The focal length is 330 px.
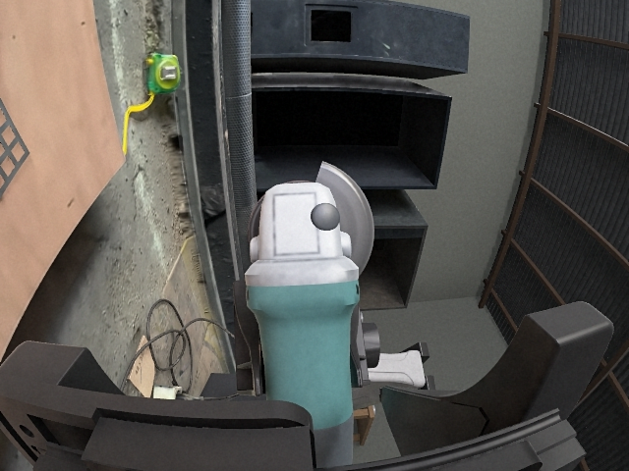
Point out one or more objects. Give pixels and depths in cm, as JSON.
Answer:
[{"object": "black power cord", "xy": [147, 331], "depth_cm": 43.8}, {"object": "brown cardboard scrap", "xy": [145, 368], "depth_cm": 41.7}, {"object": "dark grey metal beam", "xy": [188, 155], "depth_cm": 56.1}, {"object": "teal angle grinder", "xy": [289, 276], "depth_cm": 17.1}, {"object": "green tape measure", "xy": [162, 75], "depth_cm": 42.1}, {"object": "grey metal mesh sheet", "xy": [18, 136], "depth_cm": 14.1}]

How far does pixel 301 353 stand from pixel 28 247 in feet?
0.628

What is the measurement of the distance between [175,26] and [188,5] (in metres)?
0.046

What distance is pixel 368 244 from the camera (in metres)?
0.244

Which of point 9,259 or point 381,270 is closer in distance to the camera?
point 9,259

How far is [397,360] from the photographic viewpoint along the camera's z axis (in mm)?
474

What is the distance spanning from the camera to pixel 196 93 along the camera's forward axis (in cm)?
51.7

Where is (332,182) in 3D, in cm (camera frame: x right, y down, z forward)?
(1.4, -4.0, 24.4)

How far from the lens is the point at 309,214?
0.191m

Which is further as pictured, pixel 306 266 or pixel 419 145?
pixel 419 145

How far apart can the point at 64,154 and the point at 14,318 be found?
128mm

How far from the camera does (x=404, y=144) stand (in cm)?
159.1

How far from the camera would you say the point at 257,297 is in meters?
0.172

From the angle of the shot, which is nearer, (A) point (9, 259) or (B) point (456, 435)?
(B) point (456, 435)

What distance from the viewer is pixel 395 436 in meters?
0.125

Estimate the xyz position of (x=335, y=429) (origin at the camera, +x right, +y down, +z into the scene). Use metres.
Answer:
(0.013, 0.117, 0.173)

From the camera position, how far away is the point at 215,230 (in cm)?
67.3
